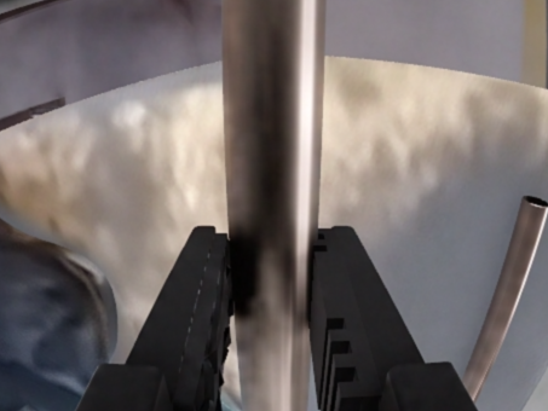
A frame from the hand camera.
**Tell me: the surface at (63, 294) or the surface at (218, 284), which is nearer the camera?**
the surface at (218, 284)

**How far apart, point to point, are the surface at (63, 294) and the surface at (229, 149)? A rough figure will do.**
15 cm

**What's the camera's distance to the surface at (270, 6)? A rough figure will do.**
5 cm

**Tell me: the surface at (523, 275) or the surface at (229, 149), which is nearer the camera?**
the surface at (229, 149)

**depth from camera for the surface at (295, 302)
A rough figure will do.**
6 cm

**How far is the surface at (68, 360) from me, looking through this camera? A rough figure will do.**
18 cm

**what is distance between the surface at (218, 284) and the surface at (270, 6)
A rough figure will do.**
4 cm

